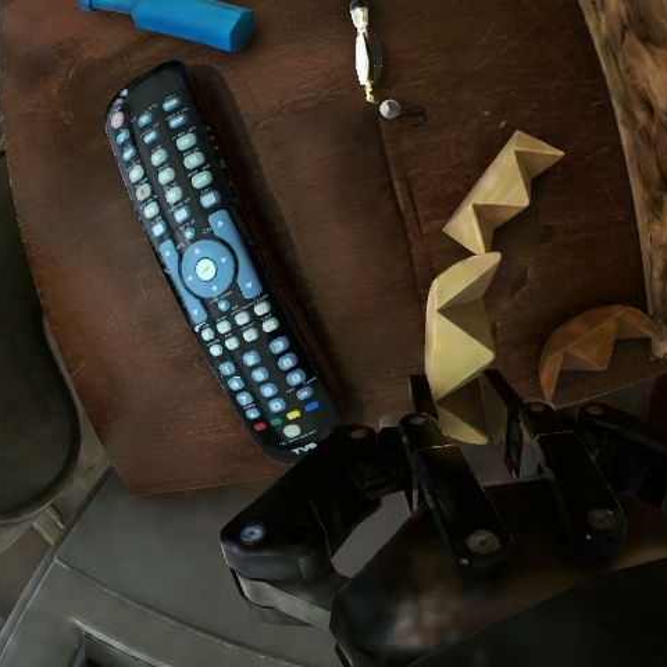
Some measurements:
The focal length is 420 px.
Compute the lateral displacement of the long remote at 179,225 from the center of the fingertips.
left 4.6 inches

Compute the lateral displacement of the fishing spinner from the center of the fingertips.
left 1.3 inches

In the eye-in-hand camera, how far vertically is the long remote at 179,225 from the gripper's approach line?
up 2.8 inches

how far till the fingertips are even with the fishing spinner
1.3 inches

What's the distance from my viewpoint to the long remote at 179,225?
6.2 inches

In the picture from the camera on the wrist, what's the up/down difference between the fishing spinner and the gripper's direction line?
up 5.5 inches

